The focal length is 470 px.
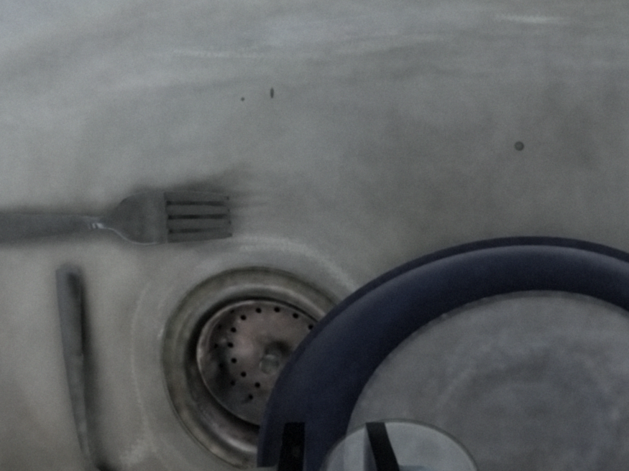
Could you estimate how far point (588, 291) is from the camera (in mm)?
149

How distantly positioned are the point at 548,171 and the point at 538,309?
0.059 m

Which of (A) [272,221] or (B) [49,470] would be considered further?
(B) [49,470]

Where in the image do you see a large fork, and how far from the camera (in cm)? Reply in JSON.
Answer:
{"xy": [145, 222], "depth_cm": 22.4}

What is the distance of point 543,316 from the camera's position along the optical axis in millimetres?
150

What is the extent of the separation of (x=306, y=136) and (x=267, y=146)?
1.9 cm

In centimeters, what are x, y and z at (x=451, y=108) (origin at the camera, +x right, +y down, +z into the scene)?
(5.7, -5.2, 18.1)

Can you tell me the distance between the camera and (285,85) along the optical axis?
0.202 meters

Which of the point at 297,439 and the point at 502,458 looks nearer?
the point at 297,439

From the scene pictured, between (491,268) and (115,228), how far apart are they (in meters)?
0.177

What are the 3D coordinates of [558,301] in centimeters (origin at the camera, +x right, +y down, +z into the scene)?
(8.0, 2.2, 13.7)

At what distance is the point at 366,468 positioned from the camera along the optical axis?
138mm

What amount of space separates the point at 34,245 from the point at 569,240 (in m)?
0.274

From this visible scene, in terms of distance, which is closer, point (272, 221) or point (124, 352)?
point (272, 221)

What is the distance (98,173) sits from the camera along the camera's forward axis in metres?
0.232

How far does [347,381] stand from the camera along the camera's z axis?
181 millimetres

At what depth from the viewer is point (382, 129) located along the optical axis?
7.51 inches

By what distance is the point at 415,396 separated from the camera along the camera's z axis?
0.581 feet
